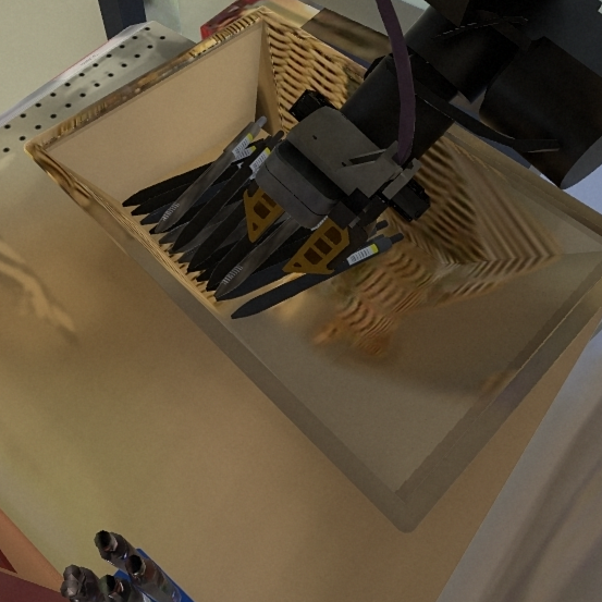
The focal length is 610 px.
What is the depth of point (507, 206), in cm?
40.0
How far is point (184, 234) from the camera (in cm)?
44.3
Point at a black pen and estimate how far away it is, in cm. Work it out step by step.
Location: (274, 297)
Edge pixels: (231, 318), (401, 233)
Size in pixels = √((401 − 231)² + (318 − 233)²) = 190 px
Physical size ≈ 14.3 cm
Distance = focal length × physical size ÷ size in pixels = 610 × 14.3 ÷ 190 = 45.9 cm
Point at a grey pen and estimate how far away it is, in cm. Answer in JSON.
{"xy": [238, 272], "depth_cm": 42.4}
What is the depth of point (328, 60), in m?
0.456
